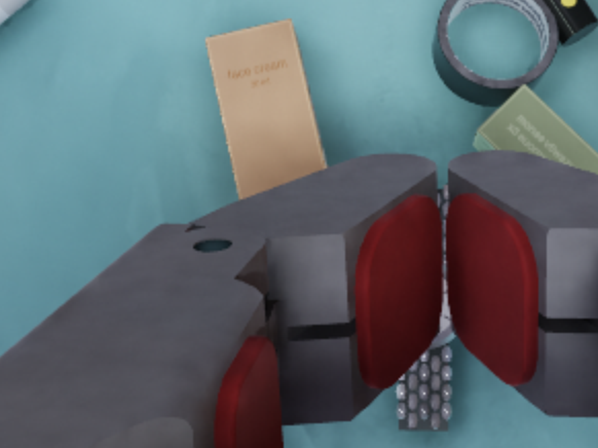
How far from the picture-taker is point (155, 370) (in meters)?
0.126

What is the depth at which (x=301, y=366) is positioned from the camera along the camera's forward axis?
176 millimetres

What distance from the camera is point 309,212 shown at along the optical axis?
179 mm

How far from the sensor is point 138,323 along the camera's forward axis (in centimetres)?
13.9

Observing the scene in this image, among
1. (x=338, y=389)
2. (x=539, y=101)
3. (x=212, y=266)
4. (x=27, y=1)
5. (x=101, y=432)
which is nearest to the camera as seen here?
(x=101, y=432)

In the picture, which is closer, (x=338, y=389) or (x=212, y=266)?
(x=212, y=266)

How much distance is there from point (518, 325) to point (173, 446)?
0.245 feet

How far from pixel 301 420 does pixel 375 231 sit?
35mm

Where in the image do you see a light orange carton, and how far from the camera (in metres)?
(255, 77), 0.325 metres

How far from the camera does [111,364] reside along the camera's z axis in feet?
0.422

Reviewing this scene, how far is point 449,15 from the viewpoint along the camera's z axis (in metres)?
0.326

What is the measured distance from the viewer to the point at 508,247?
17.3 cm

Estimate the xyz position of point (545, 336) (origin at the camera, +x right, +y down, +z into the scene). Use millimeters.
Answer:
(41, 19, 171)

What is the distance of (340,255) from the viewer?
169 mm

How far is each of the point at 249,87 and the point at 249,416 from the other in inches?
8.00

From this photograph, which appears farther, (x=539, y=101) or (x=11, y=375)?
(x=539, y=101)

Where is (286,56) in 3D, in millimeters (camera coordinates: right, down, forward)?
(-4, -52, 325)

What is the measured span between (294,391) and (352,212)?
31mm
